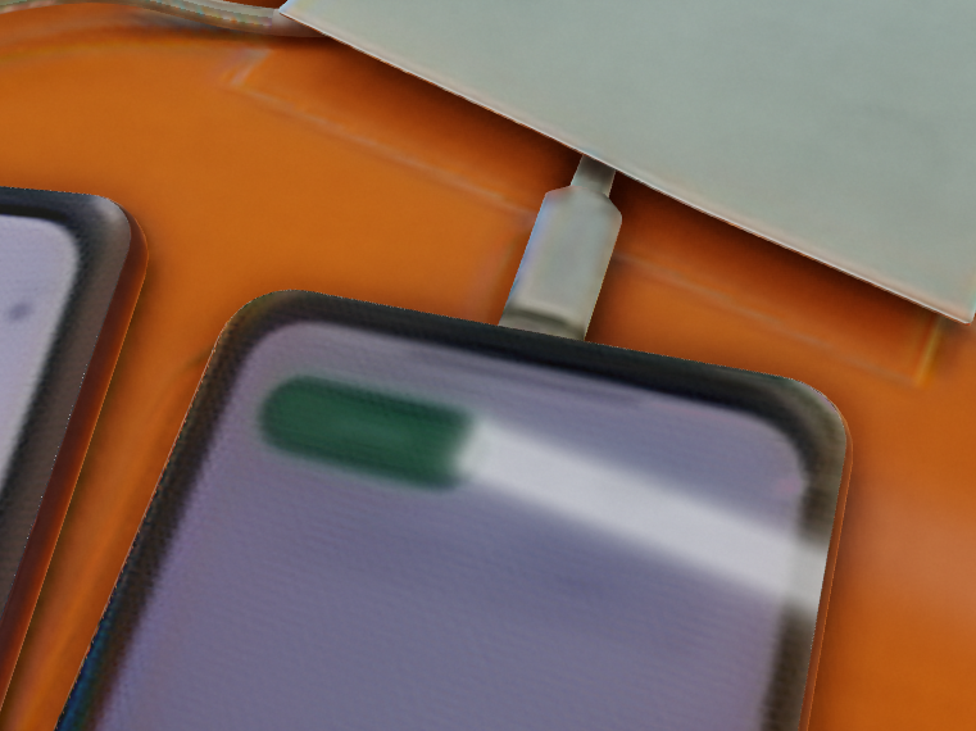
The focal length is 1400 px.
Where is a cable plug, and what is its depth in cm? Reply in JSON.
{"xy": [572, 213], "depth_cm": 18.9}
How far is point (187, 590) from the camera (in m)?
0.166
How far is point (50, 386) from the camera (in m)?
0.184
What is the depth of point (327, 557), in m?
0.166
